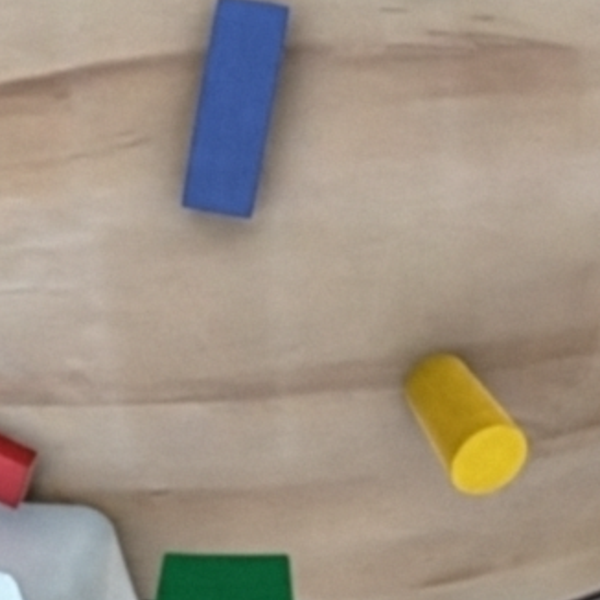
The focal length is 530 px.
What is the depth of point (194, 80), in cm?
19.0
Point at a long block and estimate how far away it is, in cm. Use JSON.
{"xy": [245, 92], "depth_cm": 17.6}
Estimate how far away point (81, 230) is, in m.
0.202
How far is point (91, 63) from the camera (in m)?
0.188
